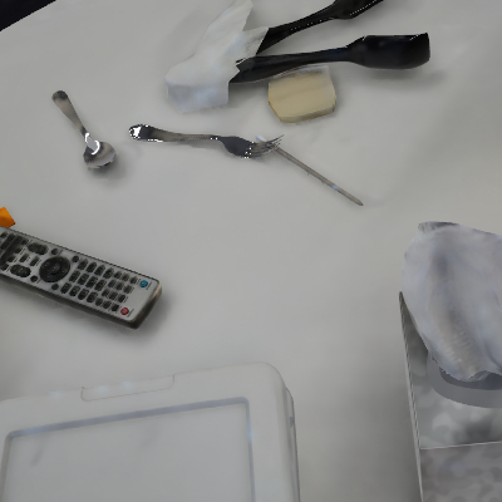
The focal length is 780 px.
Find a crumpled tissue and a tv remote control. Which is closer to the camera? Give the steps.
Crumpled tissue: at (229, 42), depth: about 85.1 cm
Tv remote control: at (124, 288), depth: about 69.6 cm
Compare the depths: 69.6 < 85.1
Answer: tv remote control
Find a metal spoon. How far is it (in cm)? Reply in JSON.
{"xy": [98, 149], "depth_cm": 83.9}
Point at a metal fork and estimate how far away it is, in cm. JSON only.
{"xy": [232, 141], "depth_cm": 80.7}
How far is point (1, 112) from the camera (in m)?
0.91
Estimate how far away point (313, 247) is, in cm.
71.8
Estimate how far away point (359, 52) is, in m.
0.82
